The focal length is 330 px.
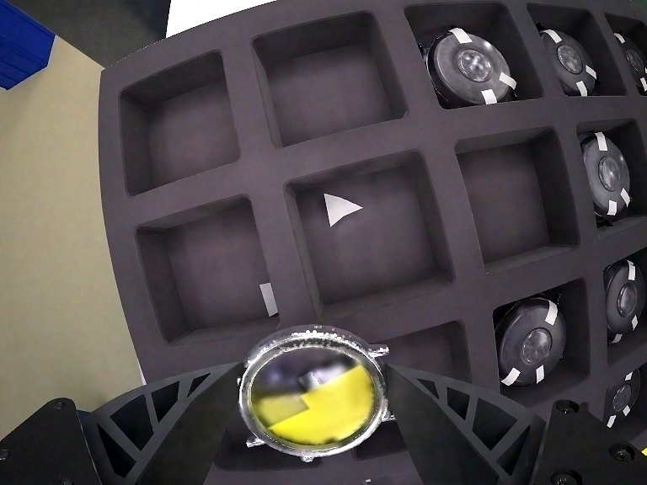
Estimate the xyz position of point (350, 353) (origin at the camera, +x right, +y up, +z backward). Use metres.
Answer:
(0.009, -0.036, -0.103)

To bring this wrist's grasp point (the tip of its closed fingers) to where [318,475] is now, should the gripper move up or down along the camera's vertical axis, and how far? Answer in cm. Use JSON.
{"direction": "down", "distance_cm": 6.5}

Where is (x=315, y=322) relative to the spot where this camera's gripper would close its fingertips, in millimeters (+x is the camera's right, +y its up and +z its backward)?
(0, 20, -27)

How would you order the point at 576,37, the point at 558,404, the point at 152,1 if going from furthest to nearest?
the point at 152,1 → the point at 576,37 → the point at 558,404

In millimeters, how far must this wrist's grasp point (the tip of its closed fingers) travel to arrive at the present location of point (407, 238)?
90

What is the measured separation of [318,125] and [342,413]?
0.446 ft

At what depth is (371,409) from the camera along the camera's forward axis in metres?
0.109

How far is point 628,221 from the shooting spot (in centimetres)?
14.0

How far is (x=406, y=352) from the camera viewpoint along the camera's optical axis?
164 millimetres

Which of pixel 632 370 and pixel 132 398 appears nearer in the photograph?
pixel 132 398

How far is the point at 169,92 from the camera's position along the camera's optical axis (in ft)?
0.533

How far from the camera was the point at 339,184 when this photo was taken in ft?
0.542

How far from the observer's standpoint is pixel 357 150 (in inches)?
5.36

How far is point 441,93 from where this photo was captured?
0.499 ft

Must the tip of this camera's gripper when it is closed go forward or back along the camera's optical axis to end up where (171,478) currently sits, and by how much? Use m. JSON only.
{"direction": "back", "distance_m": 0.060}

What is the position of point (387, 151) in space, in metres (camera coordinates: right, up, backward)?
(0.028, 0.039, -0.135)

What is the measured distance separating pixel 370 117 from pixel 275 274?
0.310 ft

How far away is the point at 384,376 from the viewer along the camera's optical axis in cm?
10.5

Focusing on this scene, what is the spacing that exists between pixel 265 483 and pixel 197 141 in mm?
192

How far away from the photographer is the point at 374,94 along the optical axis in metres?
0.163

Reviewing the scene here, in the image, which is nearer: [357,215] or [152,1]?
[357,215]

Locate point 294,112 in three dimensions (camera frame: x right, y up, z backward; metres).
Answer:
(-0.015, 0.069, -0.166)

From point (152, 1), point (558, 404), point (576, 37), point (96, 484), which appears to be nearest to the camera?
point (96, 484)

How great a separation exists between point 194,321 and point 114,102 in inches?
5.11

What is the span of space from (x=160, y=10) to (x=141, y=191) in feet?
0.818

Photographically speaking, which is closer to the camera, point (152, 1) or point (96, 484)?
point (96, 484)

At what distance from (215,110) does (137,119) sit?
1.86 inches
